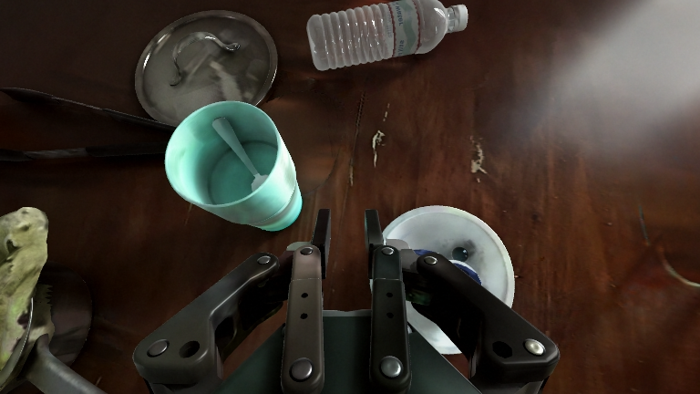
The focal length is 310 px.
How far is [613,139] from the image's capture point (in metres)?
0.369

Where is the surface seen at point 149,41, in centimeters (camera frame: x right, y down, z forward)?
(-28.6, -22.2, 44.5)

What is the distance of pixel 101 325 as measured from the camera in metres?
0.331

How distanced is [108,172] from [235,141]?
0.226 metres

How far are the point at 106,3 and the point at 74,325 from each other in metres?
0.461

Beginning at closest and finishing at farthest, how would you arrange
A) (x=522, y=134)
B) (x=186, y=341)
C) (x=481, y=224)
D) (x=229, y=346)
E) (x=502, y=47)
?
(x=186, y=341), (x=229, y=346), (x=481, y=224), (x=522, y=134), (x=502, y=47)

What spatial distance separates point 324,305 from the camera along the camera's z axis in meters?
0.327

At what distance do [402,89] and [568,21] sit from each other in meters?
0.251

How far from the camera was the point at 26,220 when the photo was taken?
0.865 feet

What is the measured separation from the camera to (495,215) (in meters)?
0.348

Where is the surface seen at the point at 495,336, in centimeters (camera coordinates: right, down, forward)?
(4.7, 4.5, 10.0)

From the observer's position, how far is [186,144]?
24.9cm

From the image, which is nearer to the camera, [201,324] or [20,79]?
[201,324]

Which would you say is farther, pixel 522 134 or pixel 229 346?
pixel 522 134

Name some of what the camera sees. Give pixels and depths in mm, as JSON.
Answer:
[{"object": "black cooking utensil", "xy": [122, 150], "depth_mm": 371}, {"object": "clear water bottle", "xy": [425, 22], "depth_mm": 365}, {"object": "spoon", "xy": [220, 124], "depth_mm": 257}, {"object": "metal kitchenware", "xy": [70, 325], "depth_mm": 302}]

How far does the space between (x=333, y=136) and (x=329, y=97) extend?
5.7 cm

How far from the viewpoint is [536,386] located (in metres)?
0.098

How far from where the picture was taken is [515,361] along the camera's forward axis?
0.093m
